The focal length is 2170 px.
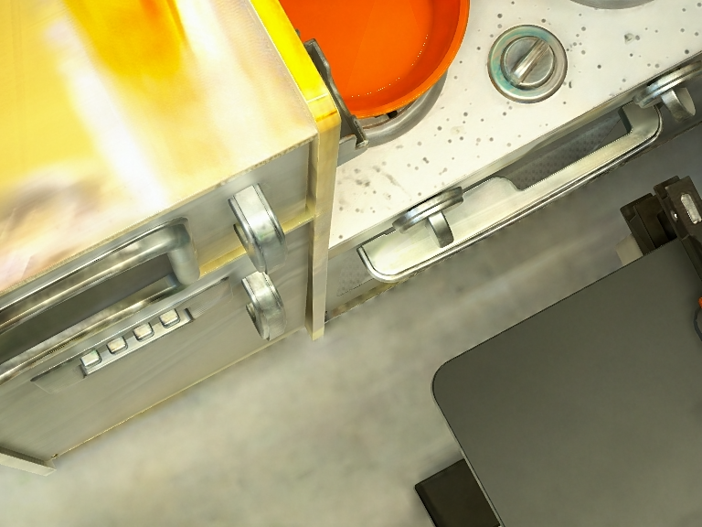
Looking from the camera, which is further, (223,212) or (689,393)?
(689,393)

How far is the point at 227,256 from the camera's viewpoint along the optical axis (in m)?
1.25

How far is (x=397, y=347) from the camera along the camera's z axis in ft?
6.57

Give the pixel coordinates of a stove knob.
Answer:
(523, 58)

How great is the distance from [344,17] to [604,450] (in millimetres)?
356

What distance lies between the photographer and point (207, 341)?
1.65m

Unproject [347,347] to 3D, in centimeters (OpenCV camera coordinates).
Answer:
(-0.3, 7.7, 200.2)

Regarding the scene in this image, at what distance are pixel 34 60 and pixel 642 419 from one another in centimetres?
45.7

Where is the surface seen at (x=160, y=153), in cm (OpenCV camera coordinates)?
(-8.8, -5.1, 99.9)

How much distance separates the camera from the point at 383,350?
6.570 ft

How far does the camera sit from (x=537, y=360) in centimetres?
127.7

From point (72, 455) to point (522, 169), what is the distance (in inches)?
21.90

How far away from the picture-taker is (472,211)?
62.10 inches

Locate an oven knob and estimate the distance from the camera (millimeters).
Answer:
[683, 102], 1501 millimeters

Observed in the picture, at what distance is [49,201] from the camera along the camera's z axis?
996 mm

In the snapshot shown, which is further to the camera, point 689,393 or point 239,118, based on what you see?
point 689,393

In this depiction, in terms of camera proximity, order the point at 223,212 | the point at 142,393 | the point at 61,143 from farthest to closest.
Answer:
the point at 142,393
the point at 223,212
the point at 61,143

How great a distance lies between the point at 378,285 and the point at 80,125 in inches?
38.80

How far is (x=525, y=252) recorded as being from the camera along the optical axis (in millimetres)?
2018
